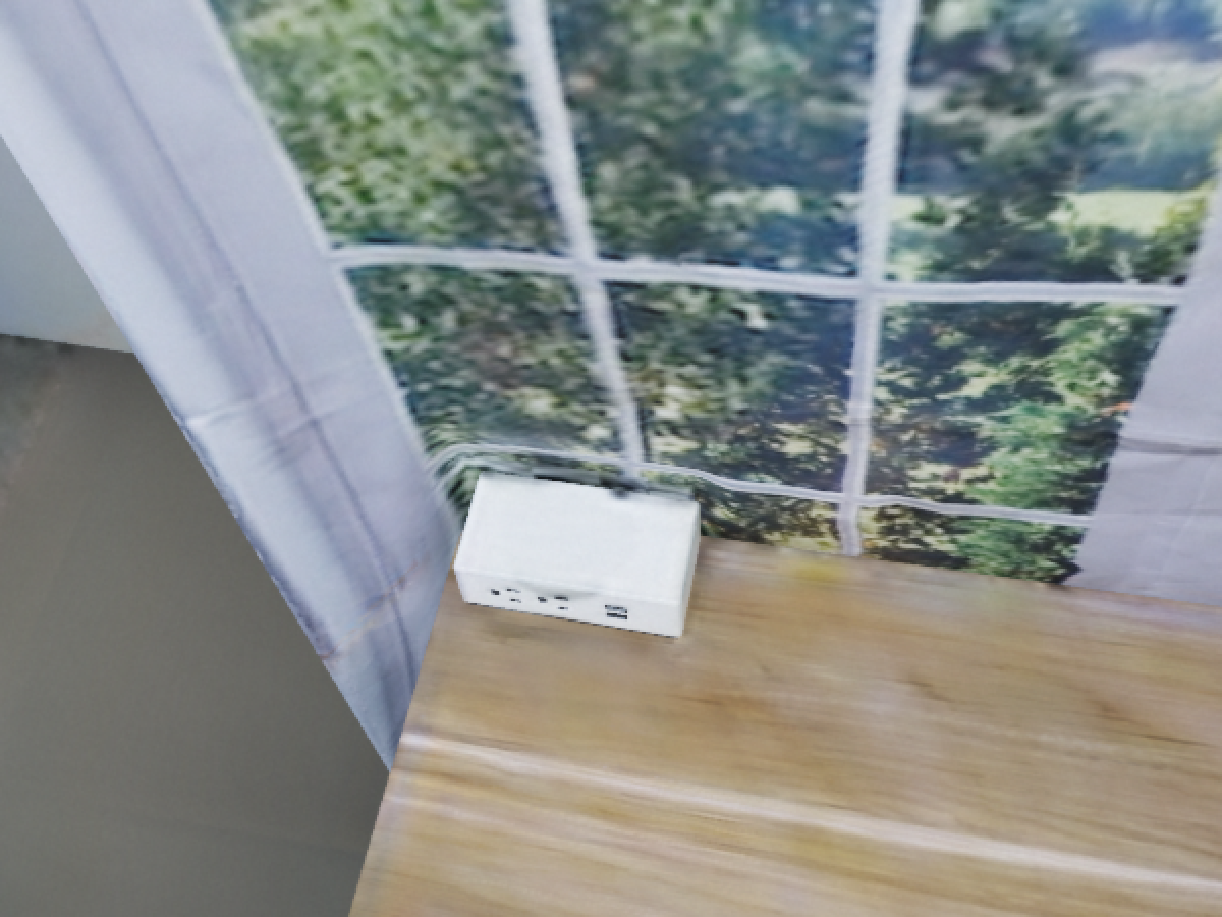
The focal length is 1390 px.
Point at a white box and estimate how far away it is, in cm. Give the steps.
Position in the image: (530, 567)
Edge pixels: (462, 532), (694, 571)
Span in pixels = √((694 − 462)² + (571 − 532)²) = 235 px
Actual span ≈ 14.4 cm
Distance from the camera = focal length × actual span / span in pixels = 1390 × 14.4 / 235 = 85.2 cm
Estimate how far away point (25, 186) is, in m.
1.862
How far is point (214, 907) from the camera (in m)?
1.731
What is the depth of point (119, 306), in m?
0.672
